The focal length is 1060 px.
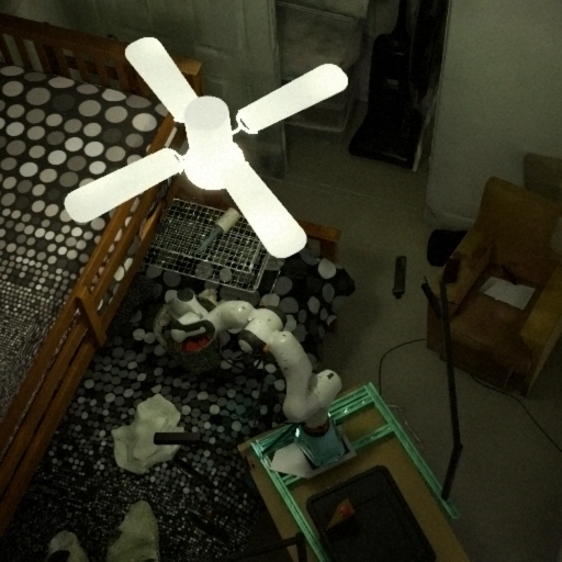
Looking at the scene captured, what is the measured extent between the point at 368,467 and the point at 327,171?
87.46 inches

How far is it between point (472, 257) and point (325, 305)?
0.732m

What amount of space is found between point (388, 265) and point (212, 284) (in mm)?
1278

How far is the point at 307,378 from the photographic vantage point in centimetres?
393.9

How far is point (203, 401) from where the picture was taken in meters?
4.449

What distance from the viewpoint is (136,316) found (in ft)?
15.379

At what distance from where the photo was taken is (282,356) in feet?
12.760

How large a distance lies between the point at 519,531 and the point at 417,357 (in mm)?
1003

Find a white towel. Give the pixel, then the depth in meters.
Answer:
(163, 414), 4.353 meters

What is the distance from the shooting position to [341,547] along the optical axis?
3911mm

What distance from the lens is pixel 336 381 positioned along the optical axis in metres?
4.017

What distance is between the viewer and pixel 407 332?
5468 millimetres

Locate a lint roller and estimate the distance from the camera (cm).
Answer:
[231, 213], 444.7 cm

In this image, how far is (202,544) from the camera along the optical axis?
4219mm

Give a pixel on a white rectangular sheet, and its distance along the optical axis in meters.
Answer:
(498, 292), 5.043 meters

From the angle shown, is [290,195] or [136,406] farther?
[290,195]

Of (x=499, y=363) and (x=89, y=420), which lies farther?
(x=499, y=363)

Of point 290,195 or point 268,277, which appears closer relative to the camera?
point 268,277

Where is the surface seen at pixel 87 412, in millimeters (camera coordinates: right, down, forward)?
(-818, 554, 4460)

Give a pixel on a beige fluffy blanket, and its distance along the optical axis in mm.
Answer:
[128,546], 4089 mm

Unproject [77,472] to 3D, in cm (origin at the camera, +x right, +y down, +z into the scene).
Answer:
(-83.2, 78.3, 431.6)
